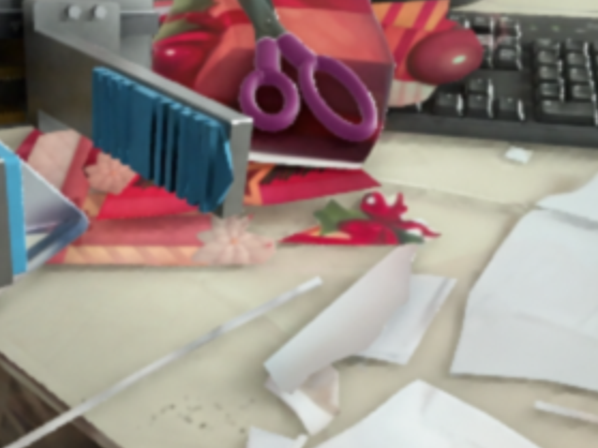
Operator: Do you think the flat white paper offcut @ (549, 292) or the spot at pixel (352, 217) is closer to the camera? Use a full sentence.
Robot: In the comparison between the flat white paper offcut @ (549, 292) and the spot at pixel (352, 217), the closer to the camera is the flat white paper offcut @ (549, 292).
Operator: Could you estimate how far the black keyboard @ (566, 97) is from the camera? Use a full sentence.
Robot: From the lens, the black keyboard @ (566, 97) is about 39.7 cm away.
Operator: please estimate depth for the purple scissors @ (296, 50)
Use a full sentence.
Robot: Relative to the camera, the purple scissors @ (296, 50) sits at a depth of 41.1 cm.
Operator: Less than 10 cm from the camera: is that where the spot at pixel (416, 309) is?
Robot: No.
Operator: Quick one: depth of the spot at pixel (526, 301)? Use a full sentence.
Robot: The distance from the camera to the spot at pixel (526, 301) is 30.0 cm.
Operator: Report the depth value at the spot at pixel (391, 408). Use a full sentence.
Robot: Relative to the camera, the spot at pixel (391, 408) sits at a depth of 26.6 cm.
